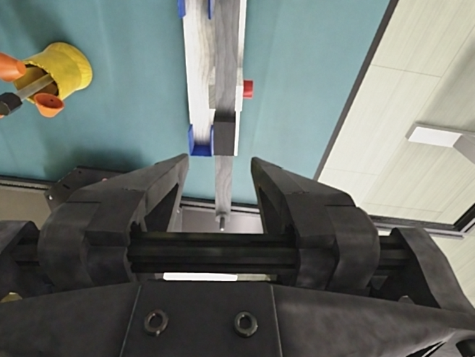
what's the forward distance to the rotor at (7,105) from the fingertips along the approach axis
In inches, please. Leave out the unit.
2.7
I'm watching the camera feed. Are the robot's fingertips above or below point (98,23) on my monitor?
below
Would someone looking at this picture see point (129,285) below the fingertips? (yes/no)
yes
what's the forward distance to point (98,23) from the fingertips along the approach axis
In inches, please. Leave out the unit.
7.3
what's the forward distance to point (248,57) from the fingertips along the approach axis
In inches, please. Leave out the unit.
7.2
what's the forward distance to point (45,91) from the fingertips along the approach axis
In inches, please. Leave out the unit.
5.9
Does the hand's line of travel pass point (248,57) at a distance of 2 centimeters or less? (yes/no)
no
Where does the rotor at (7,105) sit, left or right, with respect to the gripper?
left
